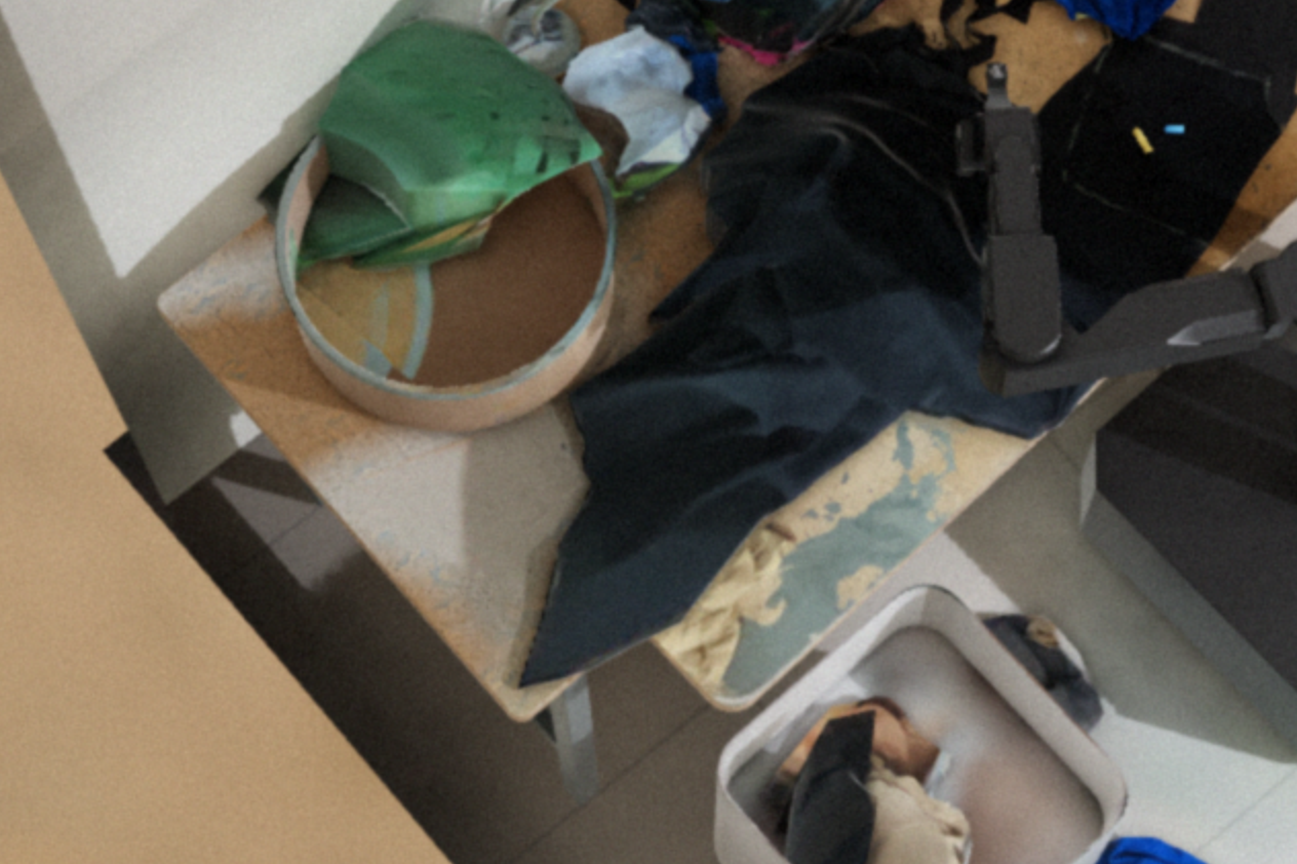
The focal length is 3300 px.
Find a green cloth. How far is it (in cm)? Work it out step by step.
Location: (405, 138)
Edge pixels: (299, 241), (532, 65)
Size in the image = √((532 - 299)² + (241 - 65)²) = 292 px
Actual size ≈ 40.8 cm
Distance from the camera = focal length × actual size / size in the image = 3300 × 40.8 / 292 = 461.1 cm
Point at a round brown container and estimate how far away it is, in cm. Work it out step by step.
Location: (548, 276)
Edge pixels: (279, 275), (611, 302)
Size in the image = √((611 - 279)² + (302 - 275)²) = 333 px
Actual size ≈ 43.3 cm
Distance from the camera = focal length × actual size / size in the image = 3300 × 43.3 / 333 = 429.1 cm
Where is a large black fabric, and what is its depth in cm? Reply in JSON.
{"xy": [801, 323], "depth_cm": 428.7}
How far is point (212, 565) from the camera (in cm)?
511.6
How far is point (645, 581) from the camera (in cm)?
424.0
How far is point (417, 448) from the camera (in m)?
4.35
